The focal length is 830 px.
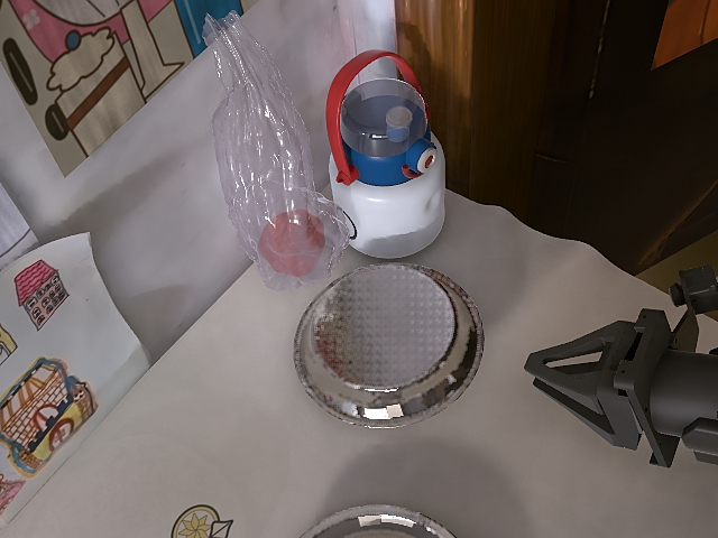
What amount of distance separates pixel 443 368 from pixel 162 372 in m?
0.25

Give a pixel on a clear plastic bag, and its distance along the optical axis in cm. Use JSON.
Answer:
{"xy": [261, 168], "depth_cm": 64.2}

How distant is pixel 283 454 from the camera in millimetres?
682

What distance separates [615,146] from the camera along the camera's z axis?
43.65 inches

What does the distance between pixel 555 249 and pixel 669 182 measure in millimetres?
589

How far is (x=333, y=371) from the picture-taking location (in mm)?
658

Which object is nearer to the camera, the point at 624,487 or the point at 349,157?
the point at 624,487

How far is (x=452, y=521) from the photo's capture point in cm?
63.8

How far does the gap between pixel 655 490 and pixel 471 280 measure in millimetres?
238

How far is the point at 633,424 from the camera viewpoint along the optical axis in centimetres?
55.6

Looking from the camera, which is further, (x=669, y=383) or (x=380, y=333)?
(x=380, y=333)

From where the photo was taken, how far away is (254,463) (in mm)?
679

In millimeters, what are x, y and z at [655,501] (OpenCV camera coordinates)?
(226, 177, 635)

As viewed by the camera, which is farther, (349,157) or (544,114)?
(544,114)

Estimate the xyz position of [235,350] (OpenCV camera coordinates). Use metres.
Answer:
(-0.111, 0.073, 0.743)

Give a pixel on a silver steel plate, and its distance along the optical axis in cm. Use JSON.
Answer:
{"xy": [386, 352], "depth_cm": 66.2}

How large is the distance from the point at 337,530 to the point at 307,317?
187 mm

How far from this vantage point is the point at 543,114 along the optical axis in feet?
3.19

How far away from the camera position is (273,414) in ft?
2.31
